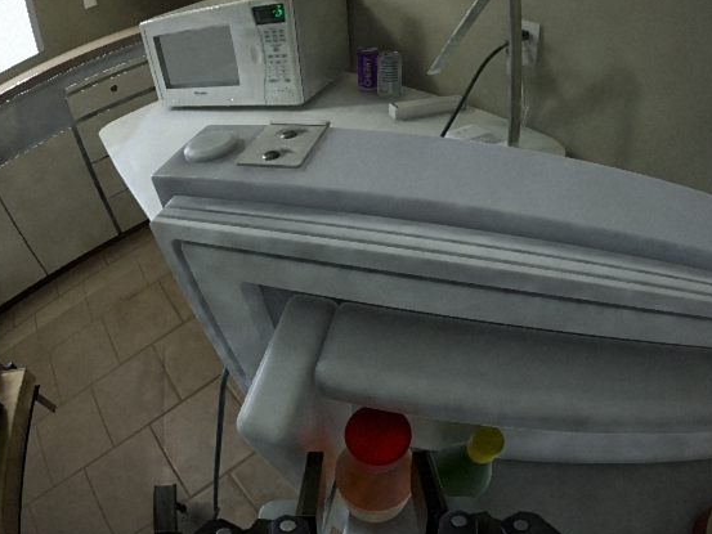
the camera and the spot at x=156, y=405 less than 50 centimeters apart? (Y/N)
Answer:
N.
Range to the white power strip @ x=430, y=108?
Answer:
84.9 centimeters.
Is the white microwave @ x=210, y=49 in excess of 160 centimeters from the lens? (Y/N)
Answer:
N.
